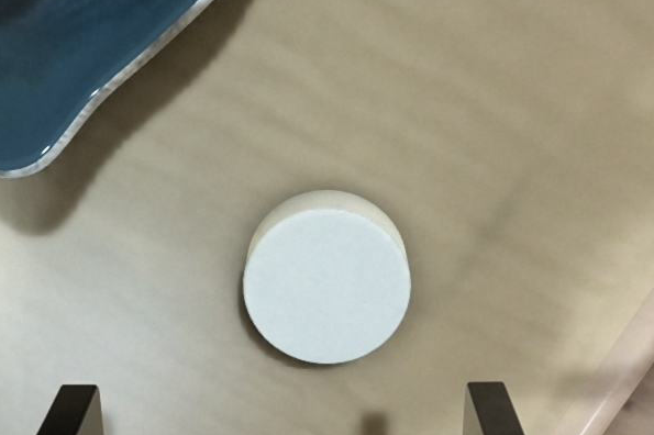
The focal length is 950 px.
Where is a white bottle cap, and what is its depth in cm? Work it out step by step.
Pixel: (328, 265)
Opposite edges: (327, 190), (327, 363)
Apparent size = 363 - 190 = 173 px
Actual size ≈ 4.6 cm
Distance = focal length * actual size / apparent size = 950 * 4.6 / 173 = 25.3 cm
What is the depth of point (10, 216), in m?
0.26
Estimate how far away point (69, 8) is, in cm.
22.4
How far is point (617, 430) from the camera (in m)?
1.15
